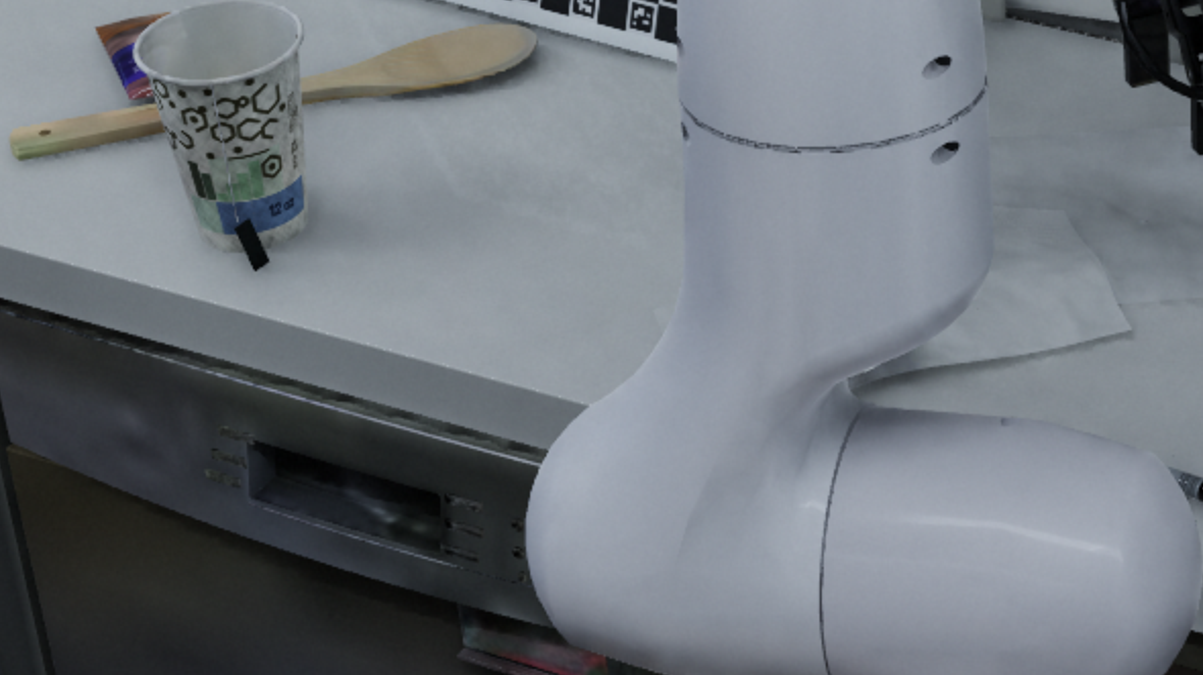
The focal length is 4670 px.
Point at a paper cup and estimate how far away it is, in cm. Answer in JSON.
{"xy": [243, 139], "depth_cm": 246.6}
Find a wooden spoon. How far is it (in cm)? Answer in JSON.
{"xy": [427, 54], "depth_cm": 266.9}
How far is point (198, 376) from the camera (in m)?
2.503
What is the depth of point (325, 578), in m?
2.531
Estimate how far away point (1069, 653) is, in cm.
169.0
